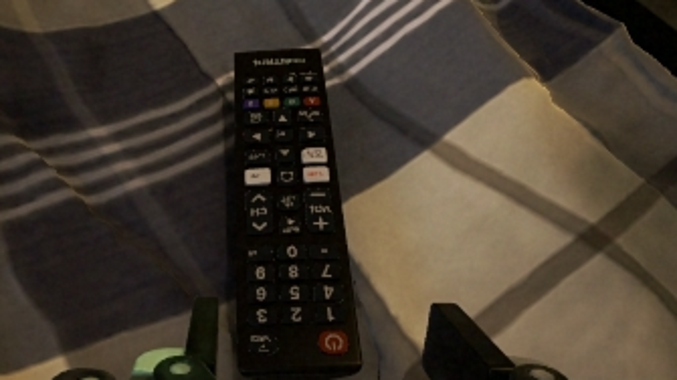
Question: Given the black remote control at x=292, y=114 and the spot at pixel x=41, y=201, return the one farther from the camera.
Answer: the black remote control at x=292, y=114

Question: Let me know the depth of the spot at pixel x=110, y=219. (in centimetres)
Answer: around 21.0 cm

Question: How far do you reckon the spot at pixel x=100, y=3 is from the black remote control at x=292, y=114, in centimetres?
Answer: around 12.2 cm

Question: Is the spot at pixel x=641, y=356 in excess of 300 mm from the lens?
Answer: no

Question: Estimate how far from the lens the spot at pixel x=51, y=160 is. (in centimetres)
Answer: around 21.2 cm

